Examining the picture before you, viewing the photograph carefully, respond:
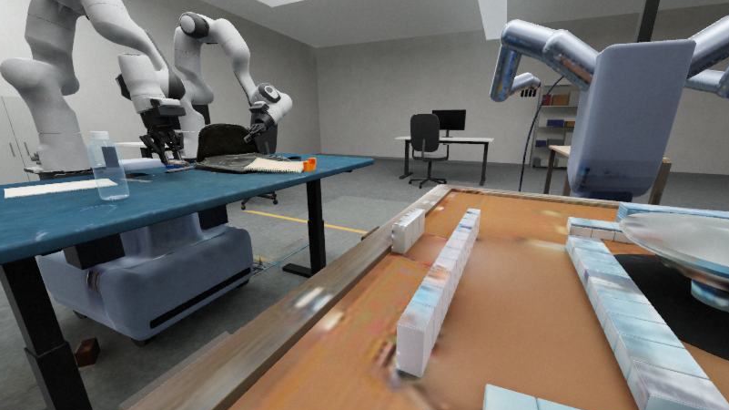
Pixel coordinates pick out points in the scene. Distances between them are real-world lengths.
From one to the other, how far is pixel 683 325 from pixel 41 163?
1763 millimetres

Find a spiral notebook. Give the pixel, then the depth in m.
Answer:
(258, 166), 1.147 m

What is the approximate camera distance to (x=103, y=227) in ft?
1.903

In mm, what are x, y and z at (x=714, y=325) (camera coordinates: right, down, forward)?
(369, 126, 263)

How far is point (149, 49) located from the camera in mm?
1056

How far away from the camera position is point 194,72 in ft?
4.847

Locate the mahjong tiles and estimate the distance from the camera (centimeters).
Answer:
(617, 302), 27.2 centimeters

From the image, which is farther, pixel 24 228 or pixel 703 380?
pixel 24 228

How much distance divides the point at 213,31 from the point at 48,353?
4.310 feet

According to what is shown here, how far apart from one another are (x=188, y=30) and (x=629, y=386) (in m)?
1.747

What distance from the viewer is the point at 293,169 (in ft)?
3.750

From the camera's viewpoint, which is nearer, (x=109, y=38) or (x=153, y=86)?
(x=153, y=86)

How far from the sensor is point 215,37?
1.375 metres

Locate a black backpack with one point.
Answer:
[226,153]

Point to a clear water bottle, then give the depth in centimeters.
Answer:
[113,178], 74.0 centimeters

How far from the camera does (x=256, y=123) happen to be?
4.725 feet

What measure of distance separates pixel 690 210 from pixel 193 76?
74.63 inches

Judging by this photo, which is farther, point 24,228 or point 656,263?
point 24,228

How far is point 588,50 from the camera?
2.561 feet

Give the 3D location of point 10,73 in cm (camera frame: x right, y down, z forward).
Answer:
(-112.3, -42.5, 100.8)

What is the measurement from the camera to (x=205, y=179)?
100.9 centimetres
